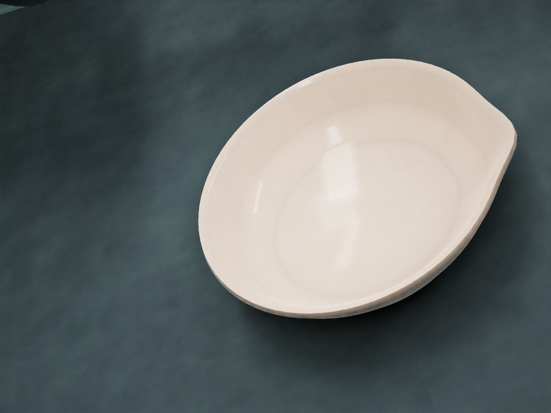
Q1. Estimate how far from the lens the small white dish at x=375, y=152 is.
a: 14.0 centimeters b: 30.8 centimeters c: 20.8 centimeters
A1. b: 30.8 centimeters

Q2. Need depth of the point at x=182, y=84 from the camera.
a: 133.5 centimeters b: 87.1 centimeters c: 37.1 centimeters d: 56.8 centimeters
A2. c: 37.1 centimeters

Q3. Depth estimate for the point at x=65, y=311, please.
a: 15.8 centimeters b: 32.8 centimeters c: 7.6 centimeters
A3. b: 32.8 centimeters

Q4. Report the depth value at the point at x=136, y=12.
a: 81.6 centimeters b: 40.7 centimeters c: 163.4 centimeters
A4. b: 40.7 centimeters

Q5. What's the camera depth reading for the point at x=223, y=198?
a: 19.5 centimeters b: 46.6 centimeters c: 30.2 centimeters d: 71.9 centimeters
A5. c: 30.2 centimeters

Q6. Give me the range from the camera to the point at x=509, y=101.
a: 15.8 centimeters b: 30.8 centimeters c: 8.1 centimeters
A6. b: 30.8 centimeters

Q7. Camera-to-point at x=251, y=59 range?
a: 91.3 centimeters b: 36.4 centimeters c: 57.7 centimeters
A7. b: 36.4 centimeters

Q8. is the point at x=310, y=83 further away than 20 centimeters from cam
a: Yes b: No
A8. a: Yes

